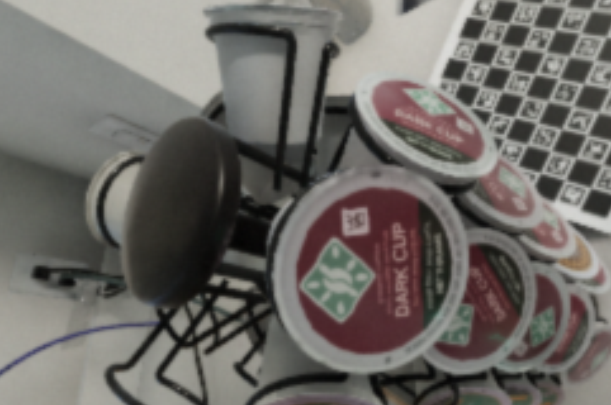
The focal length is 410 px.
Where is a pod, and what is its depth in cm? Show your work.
Location: (455, 140)
Edges: (355, 93), (496, 164)
Apparent size = sqrt((496 - 355)^2 + (164 - 93)^2) = 158 px
Real size: about 4.9 cm
Depth = focal length * real size / apparent size = 410 * 4.9 / 158 = 12.7 cm
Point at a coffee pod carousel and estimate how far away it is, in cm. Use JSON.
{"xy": [186, 211], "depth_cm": 12.2}
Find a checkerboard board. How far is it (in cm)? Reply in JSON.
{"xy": [591, 77], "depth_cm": 34.2}
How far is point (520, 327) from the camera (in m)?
0.144
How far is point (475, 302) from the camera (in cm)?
13.6
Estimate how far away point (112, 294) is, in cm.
76.2
